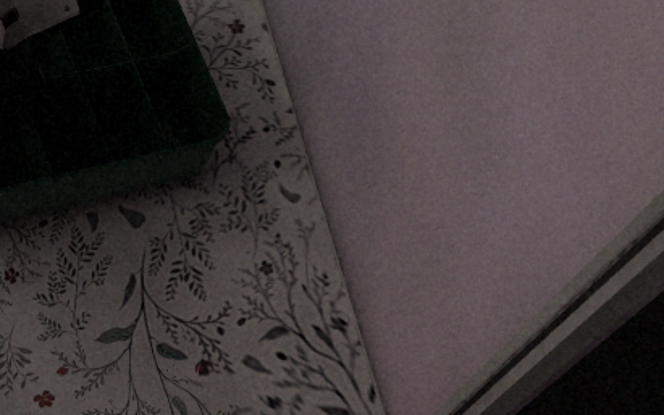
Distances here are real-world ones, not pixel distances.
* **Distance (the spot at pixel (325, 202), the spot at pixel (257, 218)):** 8 cm
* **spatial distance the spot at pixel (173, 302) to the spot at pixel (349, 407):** 20 cm
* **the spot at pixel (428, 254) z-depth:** 105 cm
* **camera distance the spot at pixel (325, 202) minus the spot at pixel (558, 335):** 45 cm
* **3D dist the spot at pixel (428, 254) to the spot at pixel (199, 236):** 27 cm
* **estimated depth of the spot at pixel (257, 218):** 123 cm
